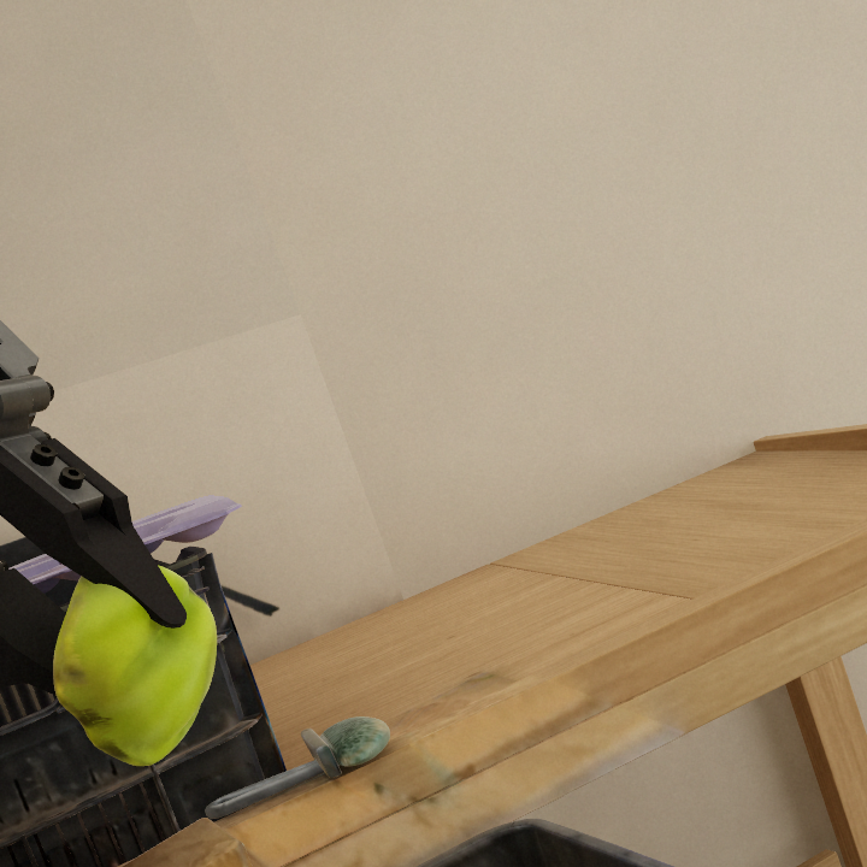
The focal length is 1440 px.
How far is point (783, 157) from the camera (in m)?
2.064
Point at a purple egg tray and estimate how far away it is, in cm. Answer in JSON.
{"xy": [174, 528], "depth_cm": 106.3}
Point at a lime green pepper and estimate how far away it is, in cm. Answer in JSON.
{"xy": [124, 684], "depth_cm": 33.3}
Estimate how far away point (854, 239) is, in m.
2.114
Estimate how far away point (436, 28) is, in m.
1.830
